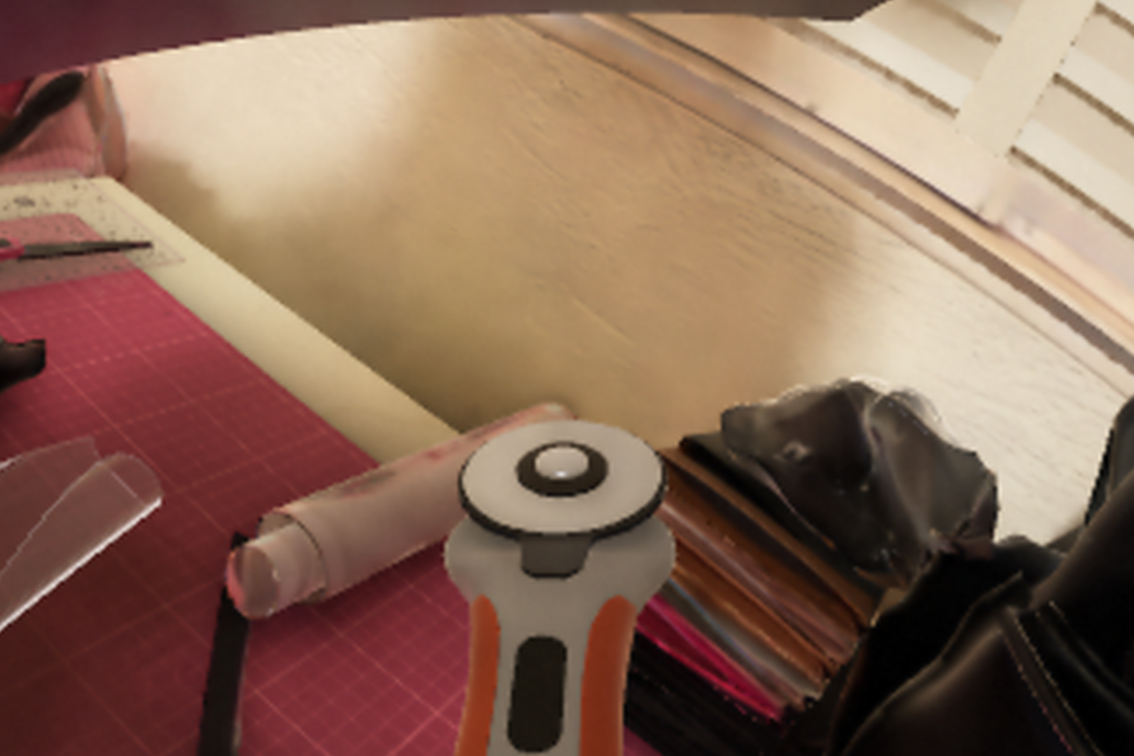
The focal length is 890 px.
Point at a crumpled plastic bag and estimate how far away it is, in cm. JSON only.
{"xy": [915, 477], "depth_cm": 30.5}
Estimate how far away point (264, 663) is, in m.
0.307
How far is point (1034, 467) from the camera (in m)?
0.439
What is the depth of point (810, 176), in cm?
44.3
